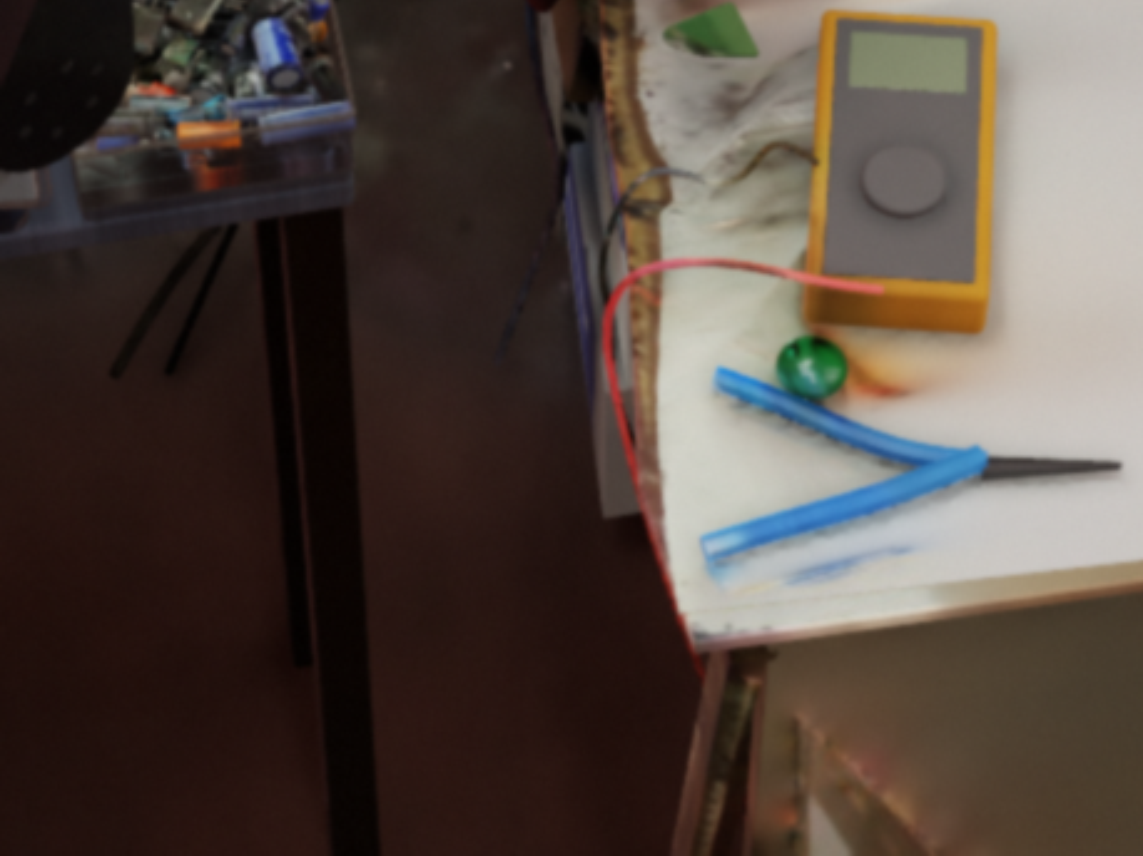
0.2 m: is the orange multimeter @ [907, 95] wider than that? No
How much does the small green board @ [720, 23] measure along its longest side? About 0.03 m
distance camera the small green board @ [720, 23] About 1.91 m
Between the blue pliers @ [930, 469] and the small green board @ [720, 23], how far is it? About 0.23 m
